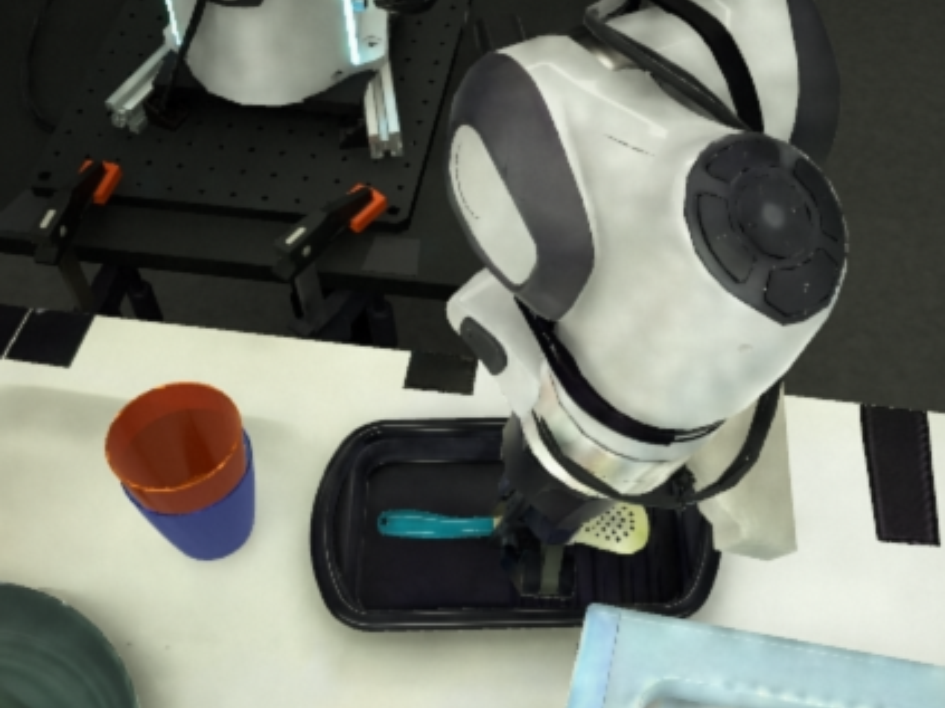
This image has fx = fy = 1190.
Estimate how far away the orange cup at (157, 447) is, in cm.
68.0
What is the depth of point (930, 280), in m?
1.981
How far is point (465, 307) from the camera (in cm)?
54.4
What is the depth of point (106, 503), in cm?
79.1
